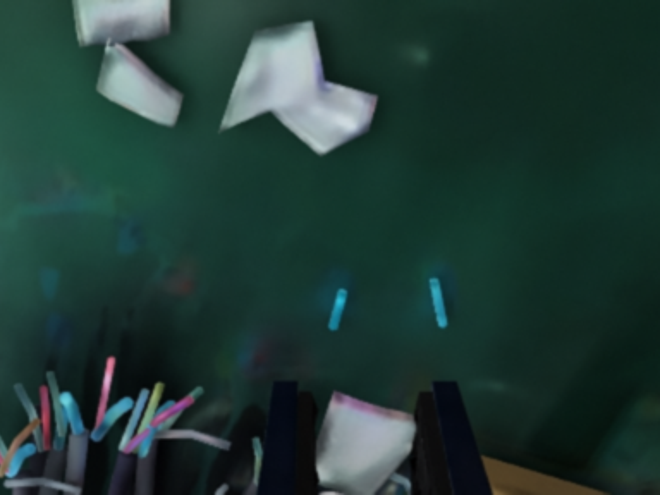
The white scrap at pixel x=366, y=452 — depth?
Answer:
5.4 inches
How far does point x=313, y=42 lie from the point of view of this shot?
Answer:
6.6 inches
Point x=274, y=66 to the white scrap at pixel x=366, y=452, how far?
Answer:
2.8 inches
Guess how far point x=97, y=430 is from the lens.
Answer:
7.0 inches
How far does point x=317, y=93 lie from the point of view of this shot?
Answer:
6.8 inches
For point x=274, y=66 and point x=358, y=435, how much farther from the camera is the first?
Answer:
1.3 inches
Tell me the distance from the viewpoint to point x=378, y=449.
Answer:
5.4 inches
